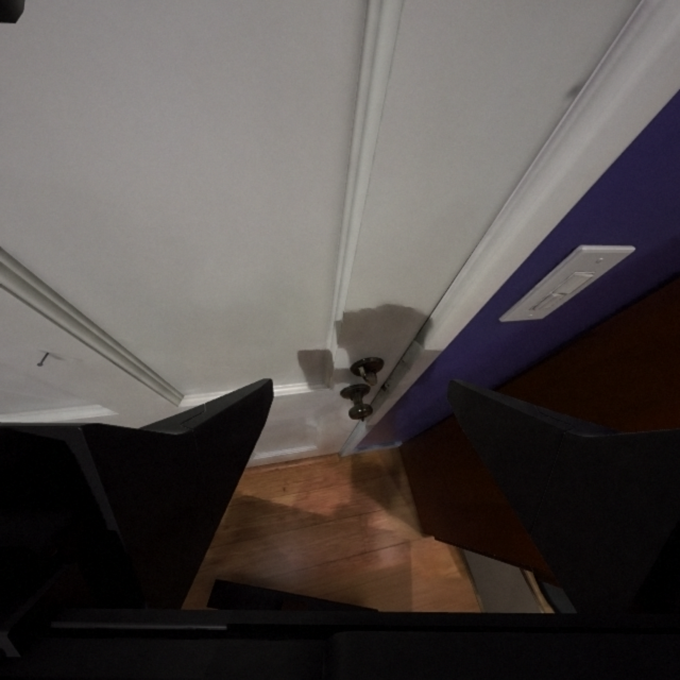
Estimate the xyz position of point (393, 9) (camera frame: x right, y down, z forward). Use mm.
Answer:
(25, -154, 102)

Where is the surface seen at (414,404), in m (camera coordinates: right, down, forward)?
(0.225, 0.193, 0.662)

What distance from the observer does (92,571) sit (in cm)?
4.0

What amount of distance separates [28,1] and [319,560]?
1422 mm

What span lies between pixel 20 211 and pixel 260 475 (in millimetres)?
1266

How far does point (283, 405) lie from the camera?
1.609ft

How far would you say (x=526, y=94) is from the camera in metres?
0.13

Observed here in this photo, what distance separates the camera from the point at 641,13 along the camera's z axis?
0.371ft

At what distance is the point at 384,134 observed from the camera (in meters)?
0.14

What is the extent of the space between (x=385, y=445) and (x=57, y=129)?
1.34 meters

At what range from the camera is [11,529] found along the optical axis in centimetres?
3.4

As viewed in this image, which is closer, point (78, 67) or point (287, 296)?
point (78, 67)

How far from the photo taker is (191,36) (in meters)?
0.11

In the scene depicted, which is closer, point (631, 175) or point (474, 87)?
point (474, 87)

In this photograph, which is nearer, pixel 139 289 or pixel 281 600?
pixel 139 289

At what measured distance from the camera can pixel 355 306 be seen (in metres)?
0.26

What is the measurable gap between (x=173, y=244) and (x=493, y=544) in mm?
1030

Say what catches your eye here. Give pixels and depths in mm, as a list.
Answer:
- light switch (582,259): 247 mm
